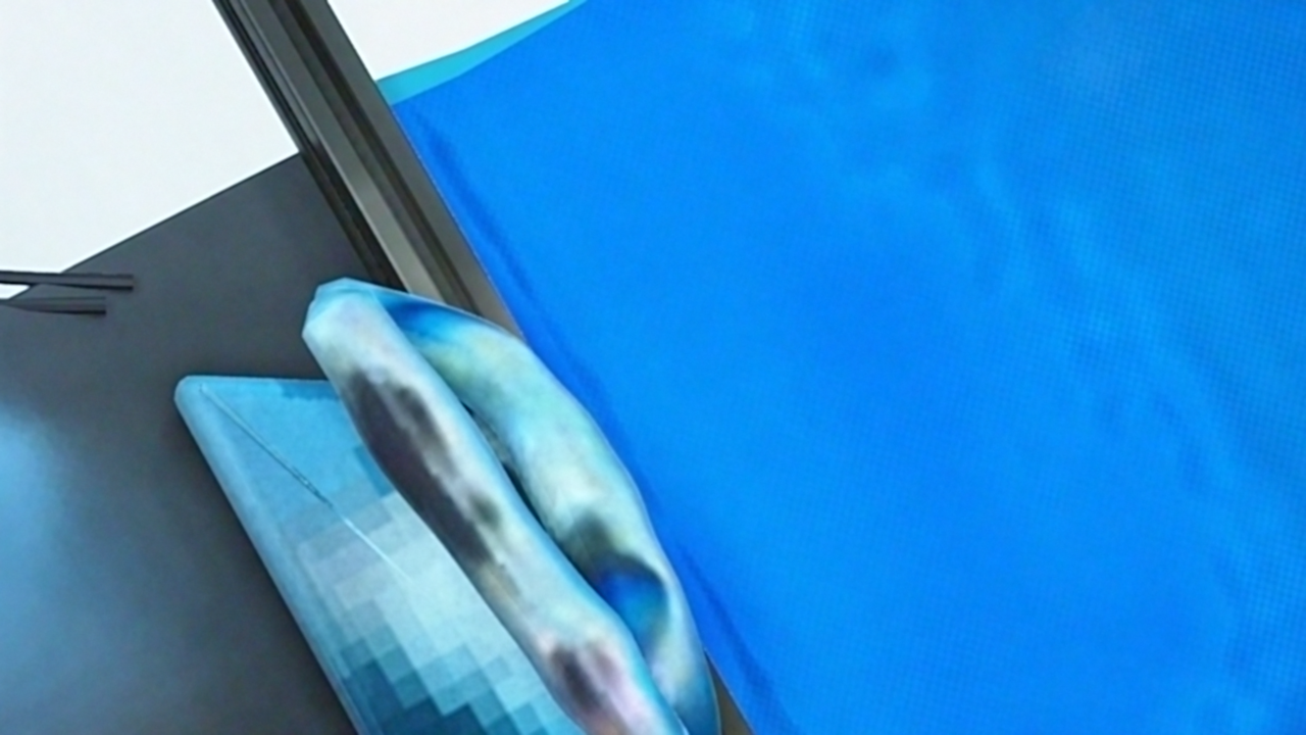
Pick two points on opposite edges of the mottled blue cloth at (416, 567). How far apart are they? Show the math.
Actual size: about 8.5 cm
Endpoints: (302, 631), (617, 456)
Size in the image = sqrt((617 - 302)^2 + (631 - 456)^2) = 360 px
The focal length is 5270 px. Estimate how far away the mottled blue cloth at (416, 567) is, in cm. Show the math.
Depth = focal length * actual size / size in the image = 5270 * 8.5 / 360 = 124.4 cm
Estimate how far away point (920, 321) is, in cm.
127.4
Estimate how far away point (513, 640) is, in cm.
120.6
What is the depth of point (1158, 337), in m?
1.288
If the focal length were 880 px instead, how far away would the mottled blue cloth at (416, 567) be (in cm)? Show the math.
Depth = focal length * actual size / size in the image = 880 * 8.5 / 360 = 20.8 cm
